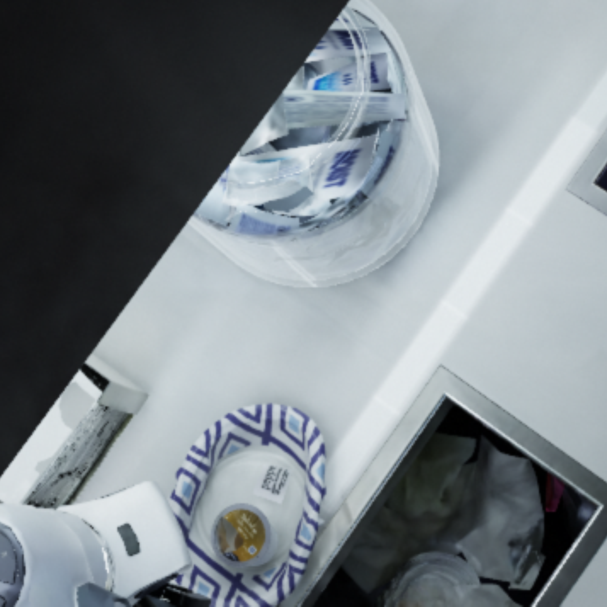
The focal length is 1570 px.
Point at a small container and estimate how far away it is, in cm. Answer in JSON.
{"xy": [242, 539], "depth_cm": 128.5}
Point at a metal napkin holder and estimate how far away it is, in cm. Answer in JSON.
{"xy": [124, 393], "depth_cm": 126.8}
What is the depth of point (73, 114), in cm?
56.3
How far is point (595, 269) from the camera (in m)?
1.291
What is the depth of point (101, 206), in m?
0.629
